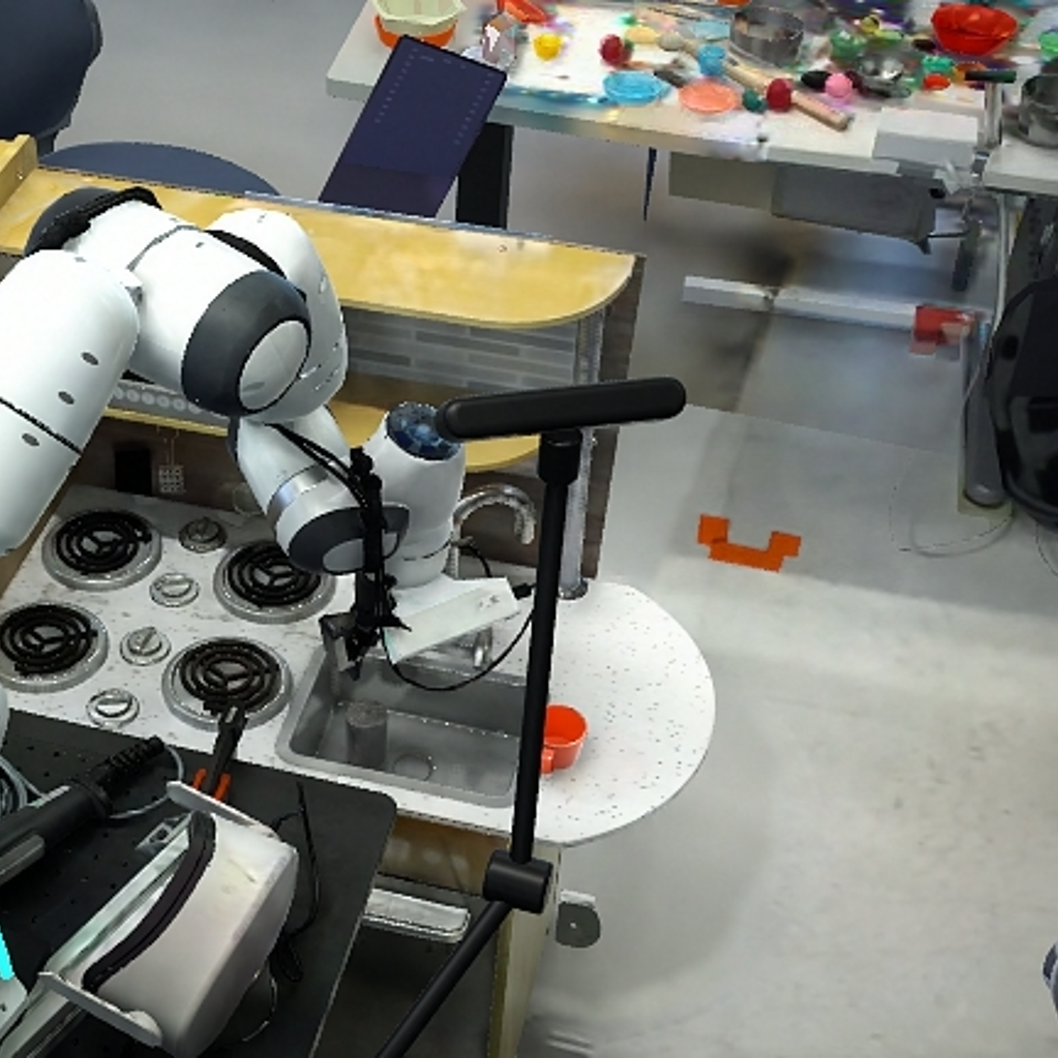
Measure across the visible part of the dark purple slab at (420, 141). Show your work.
True size ≈ 13.0 cm
Opposite edges: (362, 112), (462, 162)
Size in pixels = √((462 - 362)² + (162 - 112)²) = 112 px
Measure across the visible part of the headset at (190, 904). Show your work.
True size ≈ 19.2 cm
Opposite edges: (115, 1028), (245, 815)
Size in pixels = √((245 - 115)² + (1028 - 815)²) = 250 px
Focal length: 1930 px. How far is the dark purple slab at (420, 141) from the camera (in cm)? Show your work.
Depth = focal length · true size / size in pixels = 1930 · 13.0 / 112 = 224.0 cm
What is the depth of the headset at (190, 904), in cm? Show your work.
Depth = focal length · true size / size in pixels = 1930 · 19.2 / 250 = 148.2 cm
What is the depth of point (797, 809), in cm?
261.5
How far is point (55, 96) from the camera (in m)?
3.073
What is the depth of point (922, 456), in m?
3.215
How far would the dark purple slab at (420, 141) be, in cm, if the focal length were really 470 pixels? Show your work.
Depth = focal length · true size / size in pixels = 470 · 13.0 / 112 = 54.6 cm
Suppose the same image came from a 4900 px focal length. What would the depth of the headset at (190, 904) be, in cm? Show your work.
Depth = focal length · true size / size in pixels = 4900 · 19.2 / 250 = 376.3 cm
